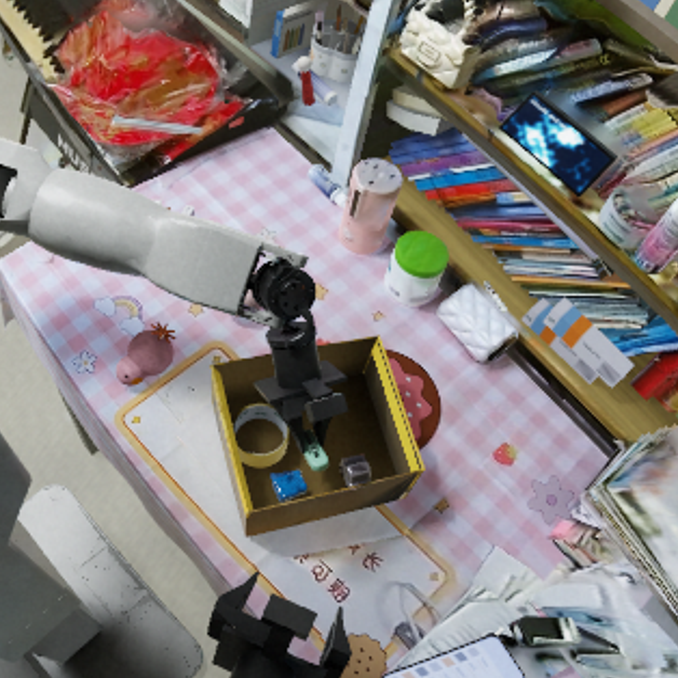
Say the depth of the point at (39, 87). Use cm. Format: JSON

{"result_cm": 132.4}

What's the depth to the point at (156, 212), in cm? Format: JSON

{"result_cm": 78.5}

Now determine: the black smartphone @ (458, 672) or the point at (184, 666), which is farther from the camera? Format: JSON

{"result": "point at (184, 666)"}

How far does the camera sit from the point at (577, 171), in cm? Format: JSON

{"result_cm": 87.9}

Does the point at (55, 551) appear deeper in the image than the point at (527, 633)? Format: JSON

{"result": true}

depth from camera for the point at (201, 42)
Use cm. Format: JSON

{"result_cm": 133.4}

